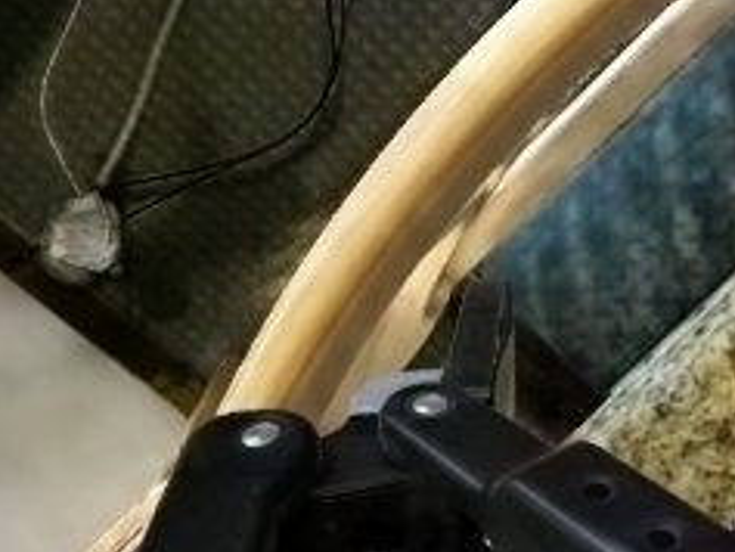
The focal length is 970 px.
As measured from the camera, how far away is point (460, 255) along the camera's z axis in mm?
769

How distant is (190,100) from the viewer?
1451mm

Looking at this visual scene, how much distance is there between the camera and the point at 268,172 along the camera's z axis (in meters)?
1.460

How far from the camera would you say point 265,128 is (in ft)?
4.729

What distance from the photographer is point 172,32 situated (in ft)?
4.681

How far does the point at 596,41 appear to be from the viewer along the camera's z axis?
1.119 feet

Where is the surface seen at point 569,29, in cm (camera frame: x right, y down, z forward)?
(6.8, -8.2, 31.7)

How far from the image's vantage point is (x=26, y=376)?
1.349 metres

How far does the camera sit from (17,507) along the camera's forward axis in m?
1.183

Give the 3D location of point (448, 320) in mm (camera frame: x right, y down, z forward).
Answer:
(129, 68, 1475)

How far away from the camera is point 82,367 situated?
4.694 feet
